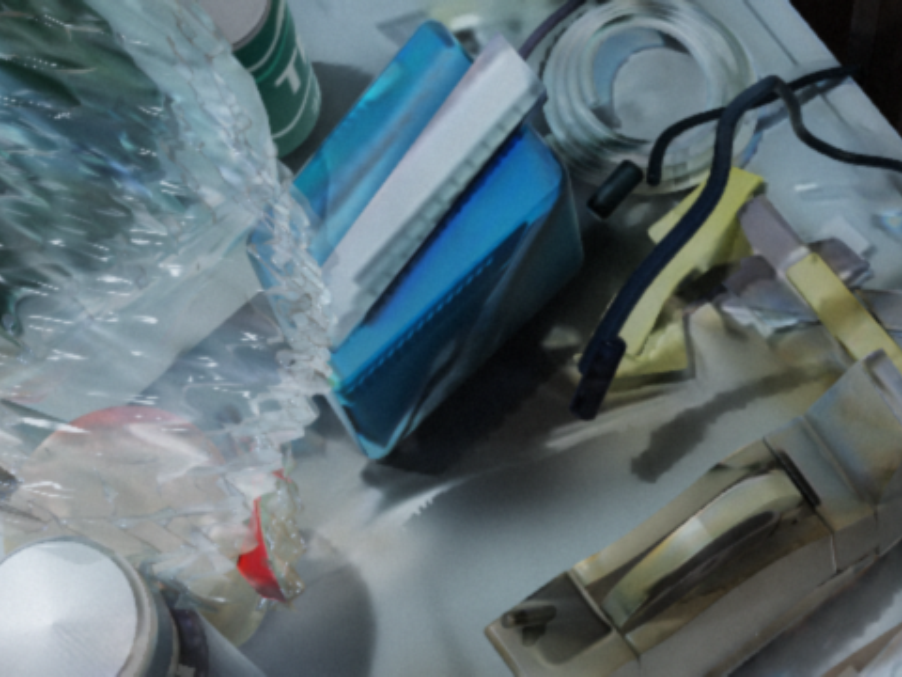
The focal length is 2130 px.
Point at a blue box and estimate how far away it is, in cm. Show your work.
Location: (495, 226)
Edge pixels: (349, 433), (569, 177)
Span in pixels = √((569 - 349)² + (433 - 177)²) = 338 px
Actual span ≈ 14.9 cm
Distance = focal length · actual span / span in pixels = 2130 · 14.9 / 338 = 93.9 cm
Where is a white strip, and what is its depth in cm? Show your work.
Location: (416, 215)
Edge pixels: (391, 174), (447, 216)
Span in pixels = √((447 - 391)² + (216 - 174)²) = 70 px
Actual span ≈ 3.2 cm
Distance = focal length · actual span / span in pixels = 2130 · 3.2 / 70 = 97.4 cm
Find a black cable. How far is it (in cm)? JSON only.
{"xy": [594, 390], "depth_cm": 90.7}
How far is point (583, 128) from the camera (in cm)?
101.1
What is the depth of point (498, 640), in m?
0.846
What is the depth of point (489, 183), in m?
0.924
